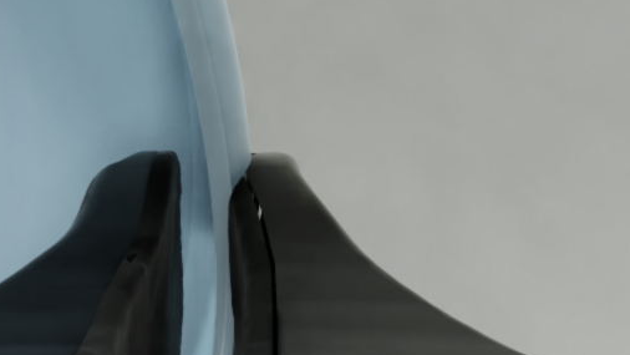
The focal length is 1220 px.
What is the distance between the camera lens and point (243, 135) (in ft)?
0.371

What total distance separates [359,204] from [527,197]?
0.034m

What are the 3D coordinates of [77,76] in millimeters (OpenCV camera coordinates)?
(-27, -11, 137)

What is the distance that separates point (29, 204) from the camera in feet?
0.486

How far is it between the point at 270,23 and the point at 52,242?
0.093 m

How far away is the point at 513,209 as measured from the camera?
22.2 cm

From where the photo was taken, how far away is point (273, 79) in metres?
0.235

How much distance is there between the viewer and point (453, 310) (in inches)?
9.27

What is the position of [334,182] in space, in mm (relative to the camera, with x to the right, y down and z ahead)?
(4, 1, 237)

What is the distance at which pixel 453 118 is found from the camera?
0.221 meters

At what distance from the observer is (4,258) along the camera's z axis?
0.154 meters

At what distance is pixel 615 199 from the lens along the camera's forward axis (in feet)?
0.700

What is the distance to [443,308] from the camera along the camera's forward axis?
236 mm

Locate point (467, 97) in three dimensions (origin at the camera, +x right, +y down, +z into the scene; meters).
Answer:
(0.027, -0.014, 0.219)
